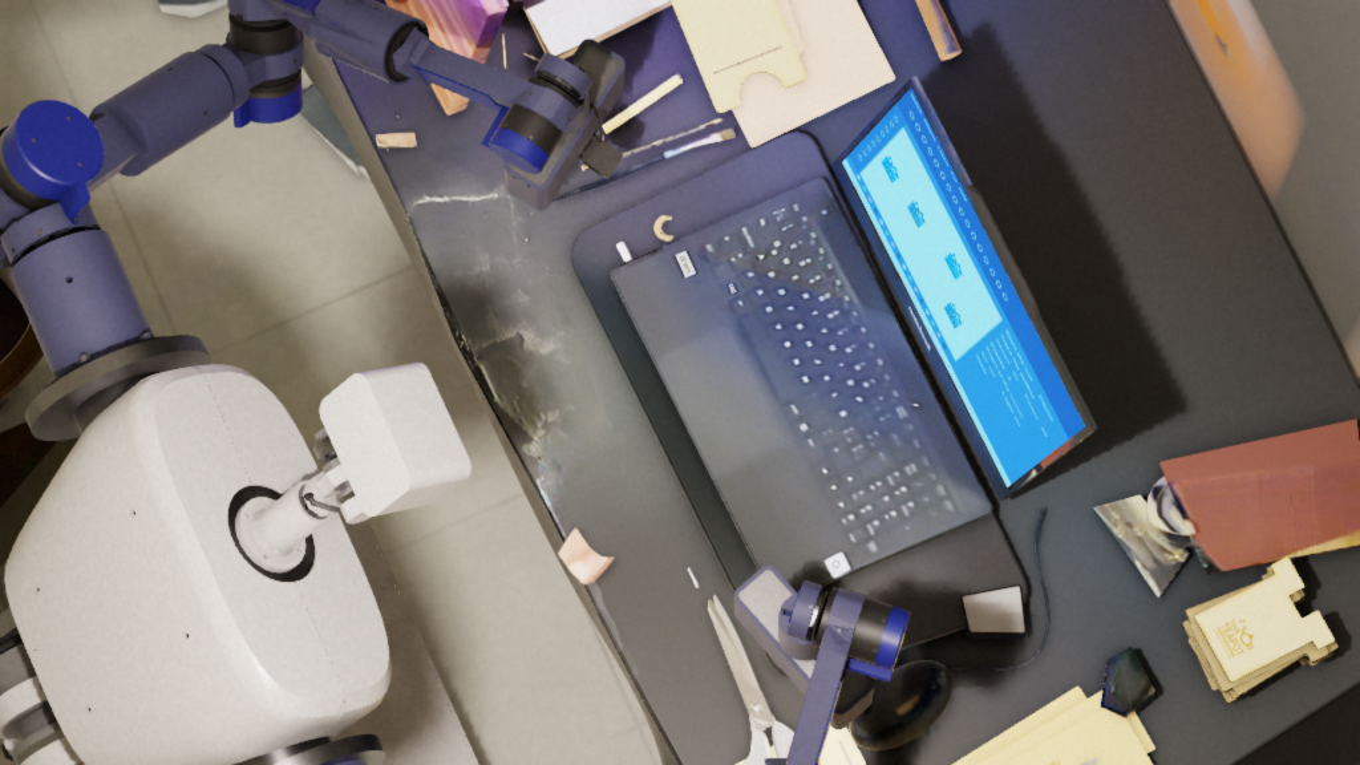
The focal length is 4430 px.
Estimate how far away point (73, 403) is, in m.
3.797
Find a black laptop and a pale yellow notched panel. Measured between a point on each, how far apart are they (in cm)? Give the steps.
Black laptop: at (865, 490), depth ≈ 425.4 cm
Pale yellow notched panel: at (707, 21), depth ≈ 437.6 cm
Offset across the image ≈ 48.4 cm
Depth offset = 437.6 − 425.4 = 12.2 cm
Straight-line distance = √(offset across the image² + depth offset²) = √(48.4² + 12.2²) = 49.9 cm
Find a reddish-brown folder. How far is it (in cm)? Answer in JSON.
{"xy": [1234, 509], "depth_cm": 424.8}
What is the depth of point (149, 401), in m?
3.719
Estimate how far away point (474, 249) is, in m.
4.351
